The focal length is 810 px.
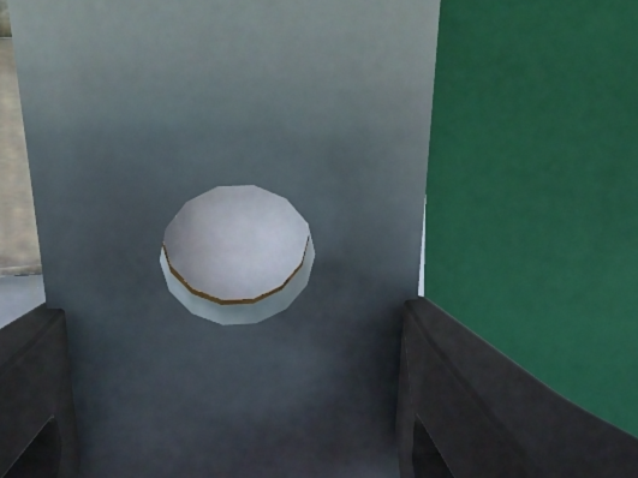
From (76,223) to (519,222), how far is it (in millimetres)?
103

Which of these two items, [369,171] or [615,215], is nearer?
[369,171]

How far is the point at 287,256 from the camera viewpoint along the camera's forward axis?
12.5 cm

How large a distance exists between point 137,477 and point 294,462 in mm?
19

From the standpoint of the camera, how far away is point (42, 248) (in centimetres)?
8.4

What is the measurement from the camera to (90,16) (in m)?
0.076

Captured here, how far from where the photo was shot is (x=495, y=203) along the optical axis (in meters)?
0.161

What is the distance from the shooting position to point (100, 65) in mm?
78

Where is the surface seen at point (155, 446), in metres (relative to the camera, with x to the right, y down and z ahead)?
(-0.019, 0.025, 0.095)

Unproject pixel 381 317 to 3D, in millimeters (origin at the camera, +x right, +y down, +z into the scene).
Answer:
(7, 9, 93)

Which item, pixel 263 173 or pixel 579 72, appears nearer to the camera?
pixel 263 173

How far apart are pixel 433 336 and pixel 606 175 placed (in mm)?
100

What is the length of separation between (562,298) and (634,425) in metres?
0.037

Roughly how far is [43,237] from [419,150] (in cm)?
4.0

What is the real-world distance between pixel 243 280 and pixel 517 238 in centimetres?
6.5

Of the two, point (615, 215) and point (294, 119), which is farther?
point (615, 215)

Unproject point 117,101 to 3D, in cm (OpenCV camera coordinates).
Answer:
(-2.0, -1.4, 7.9)

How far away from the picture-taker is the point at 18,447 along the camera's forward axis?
2.86 inches

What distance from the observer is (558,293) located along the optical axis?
0.170 metres

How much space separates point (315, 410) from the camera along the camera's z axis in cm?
9.7

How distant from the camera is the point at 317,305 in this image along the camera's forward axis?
9.2cm
